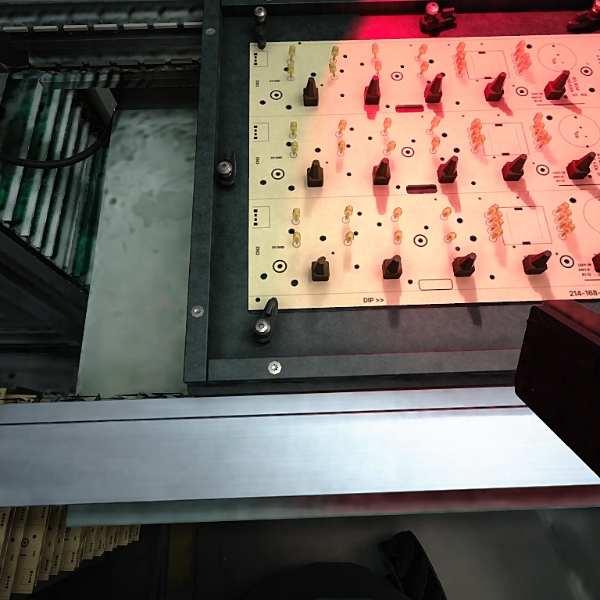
The vector from the spot at <200, 44> to the metal conveyor rails at <394, 445> has a length of 27.2 cm.
Out of the metal conveyor rails at <394, 445> and the spot at <22, 281>, the one further from the camera is the spot at <22, 281>.
Relative to the camera, the cream circuit board at <531, 268> sits at a depth of 20.4 cm.
The depth of the spot at <223, 362> is 18.7 cm.
The range from the camera to the spot at <5, 185> is 47.3 cm.
The distance between the lens and the spot at <469, 275> is 20.7 cm.
Comparing how far the spot at <550, 168> and the spot at <200, 44> are from the camera, the farther is the spot at <200, 44>.
